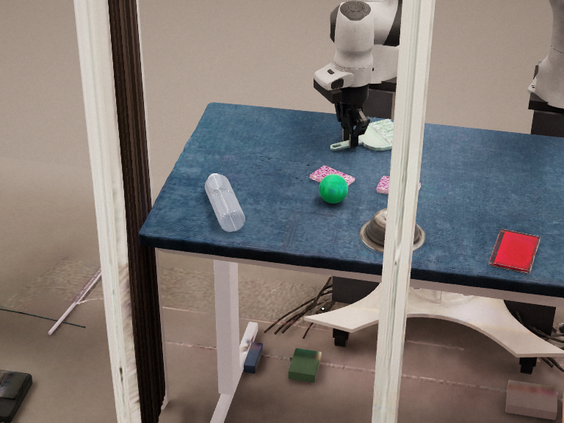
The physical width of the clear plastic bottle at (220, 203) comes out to 0.05 m.
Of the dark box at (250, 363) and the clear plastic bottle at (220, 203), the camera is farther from the dark box.
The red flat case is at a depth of 2.29 m.
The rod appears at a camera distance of 3.24 m.
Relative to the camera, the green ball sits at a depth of 2.40 m.
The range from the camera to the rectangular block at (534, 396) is 2.93 m.
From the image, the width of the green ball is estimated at 0.06 m.
